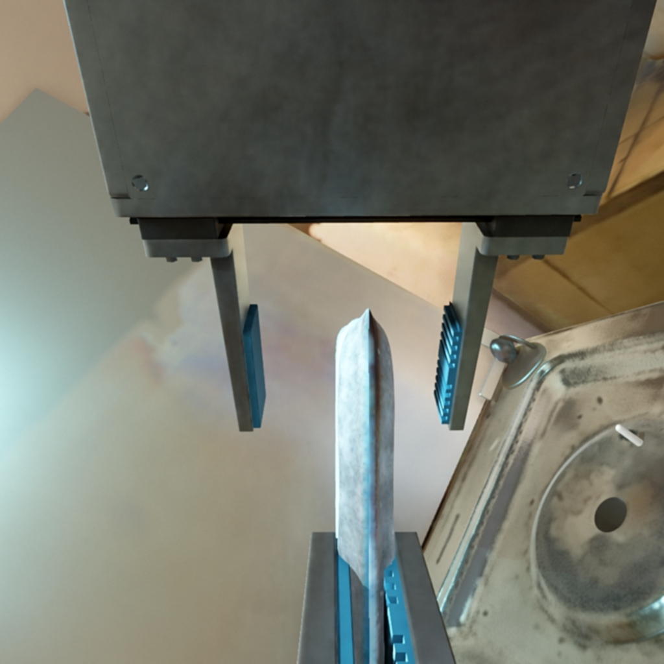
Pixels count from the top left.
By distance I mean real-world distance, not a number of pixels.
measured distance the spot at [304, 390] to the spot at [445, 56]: 14 inches.
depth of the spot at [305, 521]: 17 inches.
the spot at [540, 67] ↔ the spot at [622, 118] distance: 1 inch.
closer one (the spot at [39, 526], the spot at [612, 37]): The spot at [612, 37].
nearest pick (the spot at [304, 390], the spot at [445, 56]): The spot at [445, 56].
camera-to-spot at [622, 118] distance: 6 inches.
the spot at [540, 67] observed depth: 5 inches.
